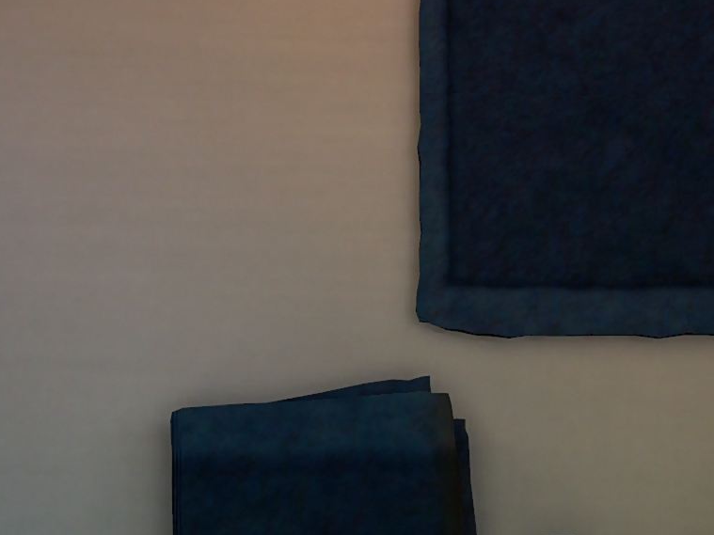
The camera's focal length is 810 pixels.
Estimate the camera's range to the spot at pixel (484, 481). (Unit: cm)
roughly 21.8 cm
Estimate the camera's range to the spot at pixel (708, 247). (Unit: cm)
roughly 23.3 cm
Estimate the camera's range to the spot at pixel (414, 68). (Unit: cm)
roughly 26.5 cm
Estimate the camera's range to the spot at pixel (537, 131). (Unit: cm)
roughly 25.0 cm
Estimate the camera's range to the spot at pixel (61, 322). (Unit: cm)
roughly 24.2 cm
